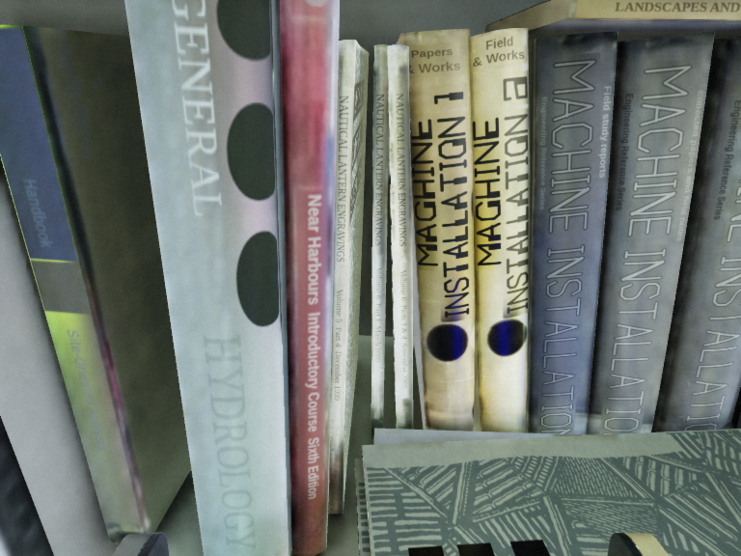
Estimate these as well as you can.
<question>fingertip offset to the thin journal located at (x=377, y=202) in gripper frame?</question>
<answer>0.0 inches to the left, 2.3 inches up, 5.6 inches forward</answer>
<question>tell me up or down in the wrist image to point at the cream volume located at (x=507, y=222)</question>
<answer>up</answer>
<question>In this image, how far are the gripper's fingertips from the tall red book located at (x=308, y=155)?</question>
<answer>4.5 inches</answer>
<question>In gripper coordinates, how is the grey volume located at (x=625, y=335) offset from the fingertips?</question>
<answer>5.3 inches to the right, 0.5 inches down, 6.0 inches forward</answer>
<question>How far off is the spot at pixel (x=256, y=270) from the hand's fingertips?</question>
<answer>3.6 inches</answer>
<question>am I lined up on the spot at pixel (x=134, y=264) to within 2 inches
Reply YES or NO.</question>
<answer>NO</answer>
